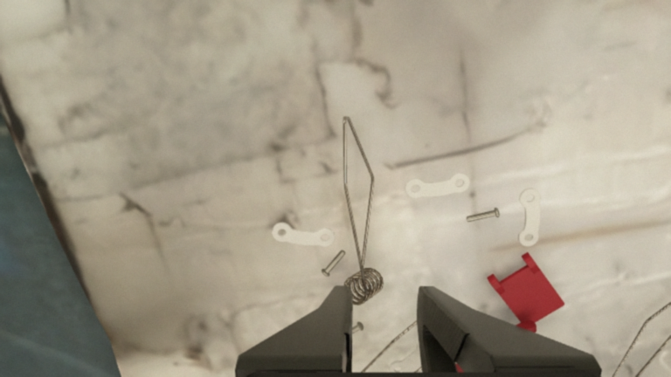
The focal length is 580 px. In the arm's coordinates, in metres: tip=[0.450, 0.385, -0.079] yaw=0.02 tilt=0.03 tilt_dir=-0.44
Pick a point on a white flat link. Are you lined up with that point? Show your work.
White flat link: pixel (439, 187)
Where the gripper would land: (377, 271)
Error right in the picture ≈ 0.020 m
Error up in the picture ≈ 0.033 m
Picture right, in the arm's axes = (cos(yaw), sin(yaw)) = (cos(0.02), sin(0.02)) = (1.000, 0.020)
Picture up, in the arm's axes = (-sin(yaw), cos(yaw)) = (-0.020, 1.000)
Move = error right * picture right + error up * picture up = 0.020 * (1.000, 0.020) + 0.033 * (-0.020, 1.000) = (0.019, 0.033) m
Goal = tip + move = (0.450, 0.385) + (0.019, 0.033) = (0.469, 0.418) m
Distance to move = sqrt(0.019^2 + 0.033^2) = 0.038 m
Lined up (within 0.02 m)? 0.038 >= 0.02, so no
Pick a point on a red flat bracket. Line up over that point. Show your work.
Red flat bracket: pixel (528, 295)
Where the gripper would land: (377, 271)
Error right in the picture ≈ 0.054 m
Error up in the picture ≈ -0.009 m
Picture right, in the arm's axes = (cos(yaw), sin(yaw)) = (cos(0.02), sin(0.02)) = (1.000, 0.020)
Picture up, in the arm's axes = (-sin(yaw), cos(yaw)) = (-0.020, 1.000)
Move = error right * picture right + error up * picture up = 0.054 * (1.000, 0.020) + (-0.009) * (-0.020, 1.000) = (0.054, -0.008) m
Goal = tip + move = (0.450, 0.385) + (0.054, -0.008) = (0.504, 0.377) m
Distance to move = sqrt(0.054^2 + (-0.008)^2) = 0.055 m
Lined up before moving (within 0.02 m)? 0.055 >= 0.02, so no
